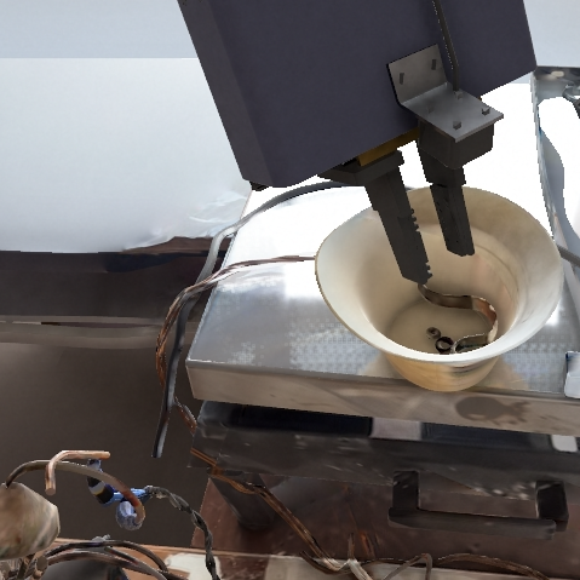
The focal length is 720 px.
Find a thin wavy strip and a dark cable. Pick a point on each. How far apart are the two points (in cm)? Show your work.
Thin wavy strip: at (472, 342), depth ≈ 47.5 cm
Dark cable: at (155, 451), depth ≈ 55.4 cm
Difference across the image ≈ 25.2 cm
Depth difference = 55.4 − 47.5 = 7.9 cm
Straight-line distance = √(difference across the image² + depth difference²) = √(25.2² + 7.9²) = 26.4 cm
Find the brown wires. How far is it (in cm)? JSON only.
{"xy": [171, 317], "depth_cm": 54.8}
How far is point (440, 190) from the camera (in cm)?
35.2
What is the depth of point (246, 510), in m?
0.596
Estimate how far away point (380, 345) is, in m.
0.396
